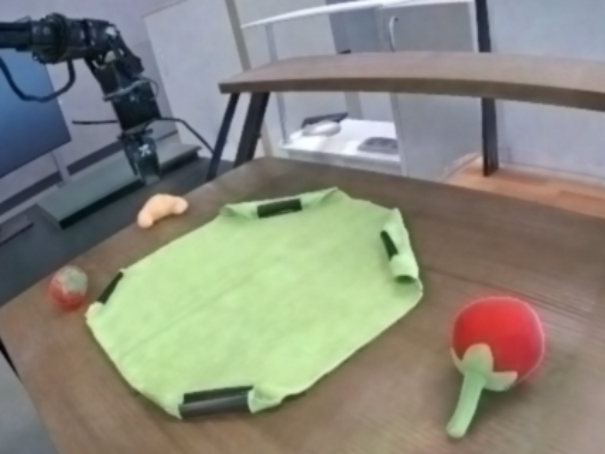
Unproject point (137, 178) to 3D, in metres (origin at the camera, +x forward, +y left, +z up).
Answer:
(1.064, 0.354, 0.109)

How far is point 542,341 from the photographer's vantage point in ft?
0.807

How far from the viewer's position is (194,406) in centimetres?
30.1

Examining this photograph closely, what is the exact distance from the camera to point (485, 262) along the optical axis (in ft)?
1.250

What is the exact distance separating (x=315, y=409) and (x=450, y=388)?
0.264 feet

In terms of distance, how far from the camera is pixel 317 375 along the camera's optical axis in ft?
1.016

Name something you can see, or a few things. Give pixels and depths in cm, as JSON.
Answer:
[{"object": "green rectangular slab", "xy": [116, 173], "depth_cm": 114.5}, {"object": "red toy radish", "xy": [494, 359], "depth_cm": 24.1}, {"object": "green cloth", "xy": [242, 303], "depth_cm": 40.7}]

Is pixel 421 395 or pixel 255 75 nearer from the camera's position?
pixel 421 395

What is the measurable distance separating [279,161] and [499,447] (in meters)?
0.542

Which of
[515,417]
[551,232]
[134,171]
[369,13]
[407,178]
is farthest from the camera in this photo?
[369,13]

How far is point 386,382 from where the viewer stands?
0.294 m

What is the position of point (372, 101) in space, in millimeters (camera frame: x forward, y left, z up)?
(1704, -231, 433)

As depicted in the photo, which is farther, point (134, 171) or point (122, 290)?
point (134, 171)

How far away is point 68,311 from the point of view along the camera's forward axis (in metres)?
0.478

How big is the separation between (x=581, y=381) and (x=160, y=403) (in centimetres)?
26.4

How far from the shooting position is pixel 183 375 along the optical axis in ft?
1.124

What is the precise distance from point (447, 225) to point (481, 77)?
0.446ft

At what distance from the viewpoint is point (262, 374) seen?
32.4 centimetres
